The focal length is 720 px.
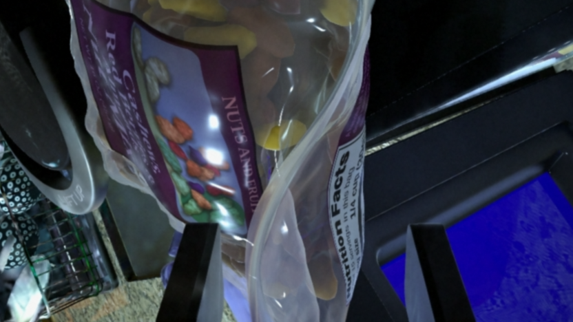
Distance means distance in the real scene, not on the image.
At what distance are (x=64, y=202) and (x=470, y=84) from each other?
35.8 centimetres

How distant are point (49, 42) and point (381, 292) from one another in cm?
24.2

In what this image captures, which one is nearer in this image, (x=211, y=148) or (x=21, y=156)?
(x=211, y=148)

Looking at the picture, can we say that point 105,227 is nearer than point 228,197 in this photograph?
No

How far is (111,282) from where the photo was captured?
51.13 inches

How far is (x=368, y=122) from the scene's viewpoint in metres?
0.234

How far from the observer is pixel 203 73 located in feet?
0.620

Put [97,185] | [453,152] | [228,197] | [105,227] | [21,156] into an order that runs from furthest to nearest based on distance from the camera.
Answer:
[105,227], [21,156], [97,185], [453,152], [228,197]

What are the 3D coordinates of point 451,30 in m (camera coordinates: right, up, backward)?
(0.045, 0.036, -0.195)

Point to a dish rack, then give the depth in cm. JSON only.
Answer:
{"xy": [90, 257], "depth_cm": 138.2}

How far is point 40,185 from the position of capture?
50.6 cm

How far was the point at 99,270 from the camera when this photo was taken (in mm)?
1364

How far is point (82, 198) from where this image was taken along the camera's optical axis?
1.524 ft

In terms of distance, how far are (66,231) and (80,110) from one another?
1.083 metres

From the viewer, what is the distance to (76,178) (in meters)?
0.454

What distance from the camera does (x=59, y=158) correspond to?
469 mm

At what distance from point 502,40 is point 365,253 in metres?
0.162

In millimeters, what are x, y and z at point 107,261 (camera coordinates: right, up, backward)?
(-318, -179, -1305)
